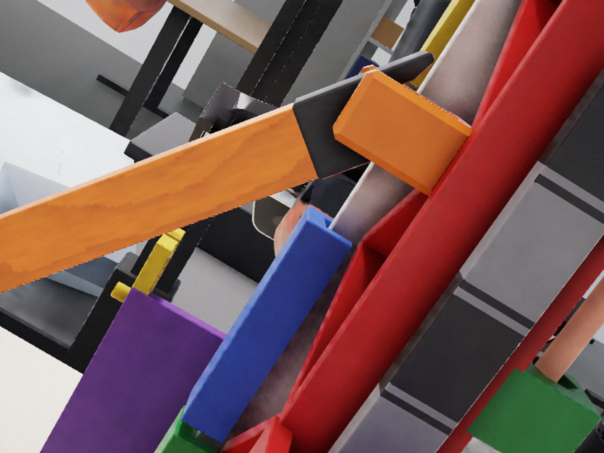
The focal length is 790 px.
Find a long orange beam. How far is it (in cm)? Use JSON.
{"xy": [242, 171], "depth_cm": 12.7}
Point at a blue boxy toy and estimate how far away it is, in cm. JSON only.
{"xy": [222, 409], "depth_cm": 16.1}
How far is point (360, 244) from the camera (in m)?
0.151
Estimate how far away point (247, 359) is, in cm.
15.8
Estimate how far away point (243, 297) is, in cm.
87.1
